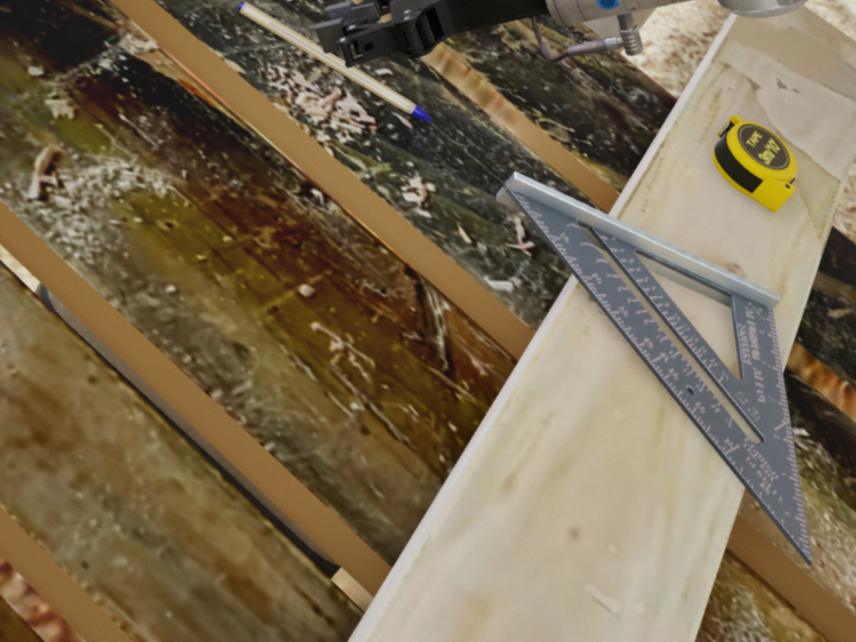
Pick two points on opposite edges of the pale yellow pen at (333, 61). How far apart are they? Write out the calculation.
True size ≈ 14.5 cm
Edges: (240, 5), (432, 121)
Size in the image = √((432 - 240)² + (121 - 5)²) = 224 px
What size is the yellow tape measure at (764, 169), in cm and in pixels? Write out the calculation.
True size ≈ 6.8 cm
Edges: (719, 131), (793, 193)
Size in the image = √((793 - 719)² + (193 - 131)²) = 97 px
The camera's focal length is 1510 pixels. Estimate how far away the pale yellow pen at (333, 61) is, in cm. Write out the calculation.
Depth = focal length × true size / size in the image = 1510 × 14.5 / 224 = 97.7 cm
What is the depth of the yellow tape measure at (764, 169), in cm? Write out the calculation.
Depth = focal length × true size / size in the image = 1510 × 6.8 / 97 = 105.9 cm
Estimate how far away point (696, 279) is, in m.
0.887
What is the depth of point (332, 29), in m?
0.941
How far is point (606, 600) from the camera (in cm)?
67.8
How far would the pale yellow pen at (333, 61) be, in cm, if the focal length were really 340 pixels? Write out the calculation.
Depth = focal length × true size / size in the image = 340 × 14.5 / 224 = 22.0 cm
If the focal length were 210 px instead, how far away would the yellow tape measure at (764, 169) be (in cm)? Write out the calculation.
Depth = focal length × true size / size in the image = 210 × 6.8 / 97 = 14.7 cm
